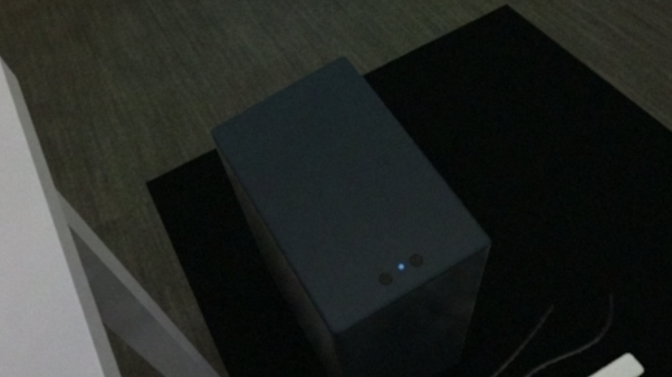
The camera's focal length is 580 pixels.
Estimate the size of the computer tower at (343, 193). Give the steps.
Real span ≈ 48.1 cm
Edge pixels: (283, 88), (445, 370)
Span in the image = √((445 - 283)² + (370 - 88)²) = 325 px
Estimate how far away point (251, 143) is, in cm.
72.1
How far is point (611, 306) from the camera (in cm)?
92.9
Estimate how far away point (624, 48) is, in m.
1.264
